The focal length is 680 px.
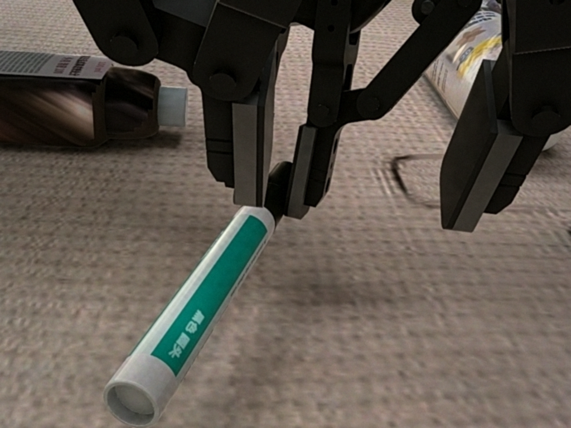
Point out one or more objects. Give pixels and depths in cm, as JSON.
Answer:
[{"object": "dark brown bottle", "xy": [90, 106], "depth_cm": 37.2}]

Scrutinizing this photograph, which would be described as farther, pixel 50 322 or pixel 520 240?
pixel 520 240

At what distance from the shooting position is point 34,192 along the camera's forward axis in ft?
1.12

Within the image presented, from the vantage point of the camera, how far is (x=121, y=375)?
0.17 metres

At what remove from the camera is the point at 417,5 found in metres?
0.24

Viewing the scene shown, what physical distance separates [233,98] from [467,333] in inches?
6.98

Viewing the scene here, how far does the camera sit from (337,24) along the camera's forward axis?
241mm

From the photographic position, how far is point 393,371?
0.818 feet

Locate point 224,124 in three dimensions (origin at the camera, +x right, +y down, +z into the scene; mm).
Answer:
(-13, -19, 147)

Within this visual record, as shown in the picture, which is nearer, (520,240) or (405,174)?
(520,240)

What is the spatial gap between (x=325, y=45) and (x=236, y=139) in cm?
11.2

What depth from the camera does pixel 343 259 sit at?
31.2 centimetres

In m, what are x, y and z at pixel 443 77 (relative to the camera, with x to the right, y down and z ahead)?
(0.113, -0.098, 0.485)

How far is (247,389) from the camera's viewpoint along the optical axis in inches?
9.25

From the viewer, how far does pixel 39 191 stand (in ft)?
1.12

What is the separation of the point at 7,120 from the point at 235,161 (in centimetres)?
26.7
